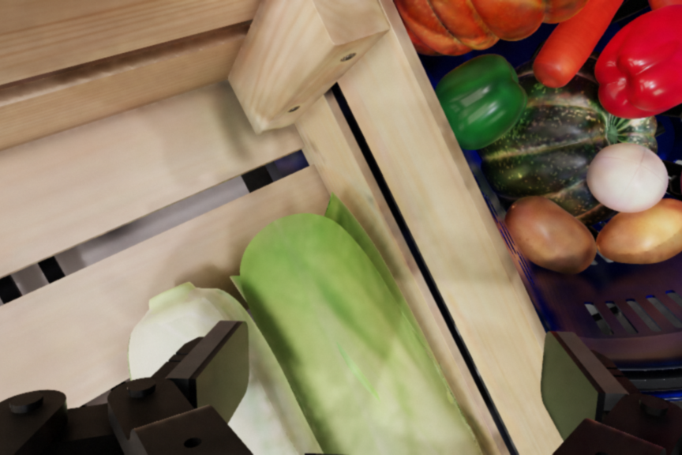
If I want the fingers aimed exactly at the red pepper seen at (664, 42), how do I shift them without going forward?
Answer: Right: 203 mm, then up: 132 mm.
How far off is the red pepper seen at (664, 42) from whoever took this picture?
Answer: 376 mm.
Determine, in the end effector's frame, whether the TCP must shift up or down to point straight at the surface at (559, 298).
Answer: Down.
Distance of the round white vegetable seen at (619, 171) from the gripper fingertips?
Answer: 326 mm.
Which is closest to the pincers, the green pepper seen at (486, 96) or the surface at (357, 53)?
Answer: The surface at (357, 53).
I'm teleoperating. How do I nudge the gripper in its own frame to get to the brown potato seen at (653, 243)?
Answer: Right: 214 mm, then down: 26 mm, then forward: 266 mm.
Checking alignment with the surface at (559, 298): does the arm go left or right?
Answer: Right.
